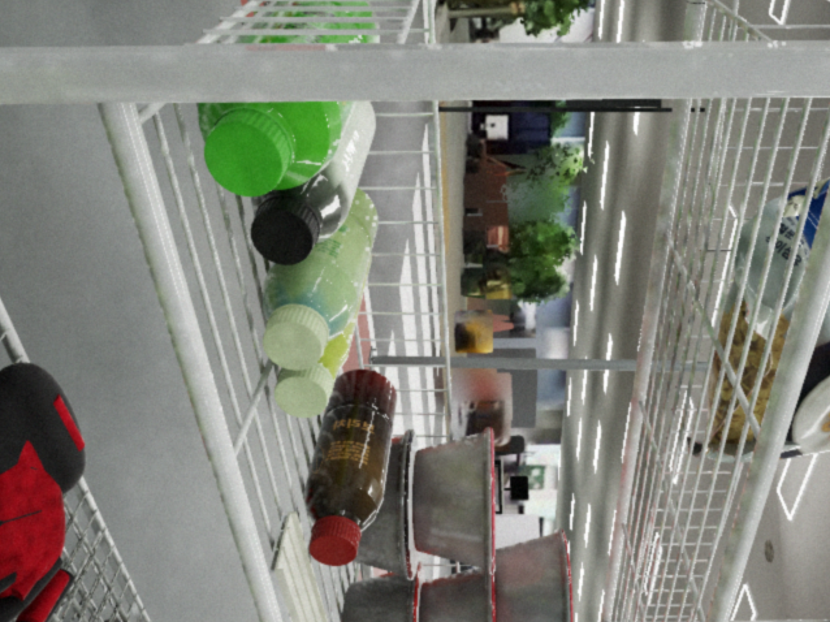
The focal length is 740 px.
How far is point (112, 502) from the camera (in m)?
0.973
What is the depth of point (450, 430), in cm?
67.6
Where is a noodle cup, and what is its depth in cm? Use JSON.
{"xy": [457, 475], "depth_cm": 58.5}
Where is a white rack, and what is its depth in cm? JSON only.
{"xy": [707, 67], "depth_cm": 24.8}
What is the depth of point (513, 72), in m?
0.249
